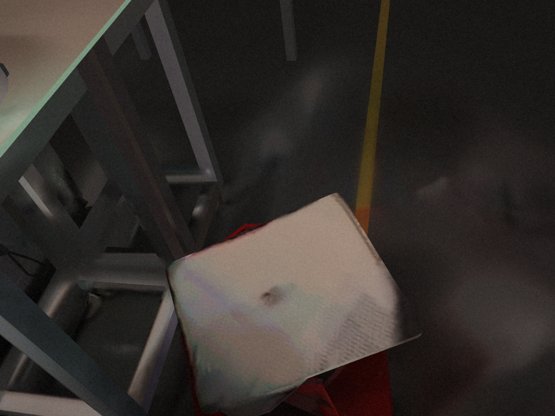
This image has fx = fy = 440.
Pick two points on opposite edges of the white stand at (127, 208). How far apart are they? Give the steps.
Real size ≈ 62.2 cm
Endpoints: (3, 208), (236, 208)
Size in pixels = 236 − 3 = 233 px
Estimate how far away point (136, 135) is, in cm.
83.6
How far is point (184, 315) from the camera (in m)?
0.694
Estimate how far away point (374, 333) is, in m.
0.635
